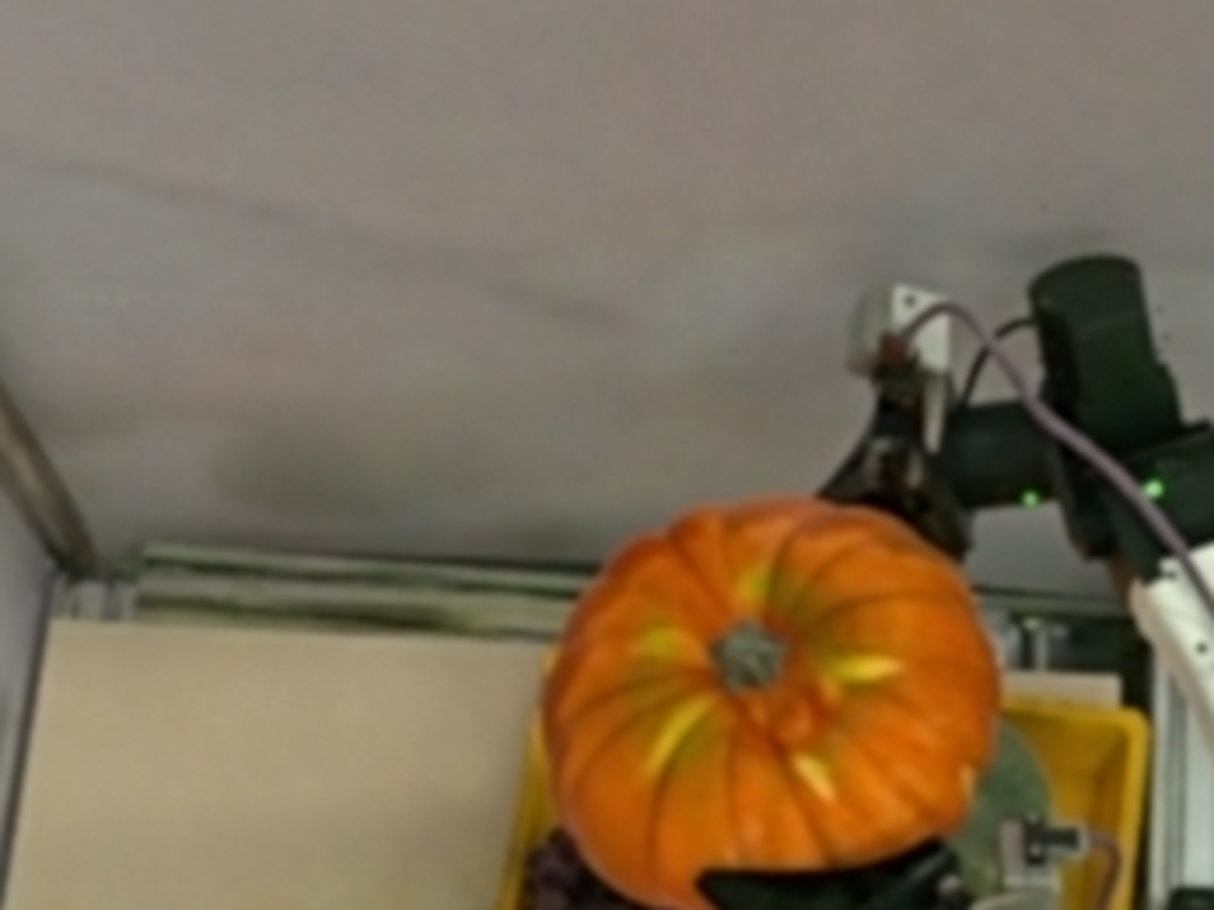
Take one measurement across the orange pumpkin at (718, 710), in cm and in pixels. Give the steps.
Actual span ≈ 23.2 cm
Edges: (550, 774), (979, 613)
Apparent span = √((979 − 550)² + (774 − 613)²) = 458 px
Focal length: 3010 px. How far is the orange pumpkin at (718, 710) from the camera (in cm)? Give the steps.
Depth = focal length × actual span ÷ apparent span = 3010 × 23.2 ÷ 458 = 152.5 cm
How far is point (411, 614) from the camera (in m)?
2.016
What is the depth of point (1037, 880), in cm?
148.5
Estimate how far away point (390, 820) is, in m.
1.941
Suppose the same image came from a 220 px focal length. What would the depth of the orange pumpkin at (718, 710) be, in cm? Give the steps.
Depth = focal length × actual span ÷ apparent span = 220 × 23.2 ÷ 458 = 11.1 cm
